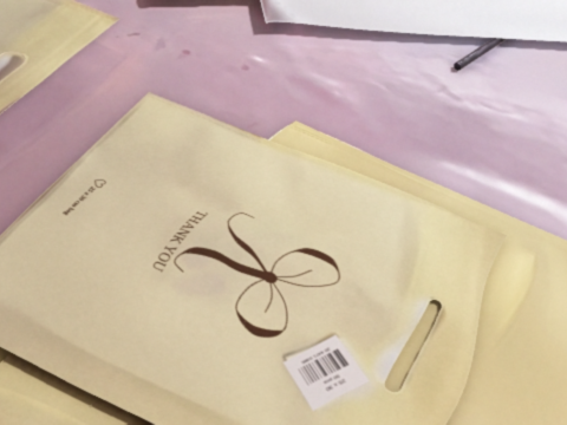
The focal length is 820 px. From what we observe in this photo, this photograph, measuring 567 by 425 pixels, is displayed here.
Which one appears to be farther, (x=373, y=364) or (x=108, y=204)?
(x=108, y=204)

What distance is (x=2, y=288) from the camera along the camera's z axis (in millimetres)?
510

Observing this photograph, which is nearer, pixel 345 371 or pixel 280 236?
pixel 345 371

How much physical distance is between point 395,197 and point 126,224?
194 millimetres

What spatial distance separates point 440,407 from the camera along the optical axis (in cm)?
48.2

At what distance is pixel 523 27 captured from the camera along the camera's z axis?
2.573 feet

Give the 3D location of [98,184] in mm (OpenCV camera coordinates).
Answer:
(-131, -20, 580)

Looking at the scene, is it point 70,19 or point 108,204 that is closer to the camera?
point 108,204

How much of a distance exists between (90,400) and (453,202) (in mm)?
298

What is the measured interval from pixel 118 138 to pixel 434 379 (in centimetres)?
29.2

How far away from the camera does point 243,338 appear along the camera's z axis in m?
0.502

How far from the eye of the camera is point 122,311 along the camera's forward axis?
507mm

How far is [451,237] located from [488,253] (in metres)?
0.027

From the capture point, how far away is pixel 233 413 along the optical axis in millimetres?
466

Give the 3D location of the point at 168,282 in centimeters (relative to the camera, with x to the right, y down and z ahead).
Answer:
(-7.4, 4.5, 52.6)

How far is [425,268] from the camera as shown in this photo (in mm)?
556

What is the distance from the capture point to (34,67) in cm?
68.0
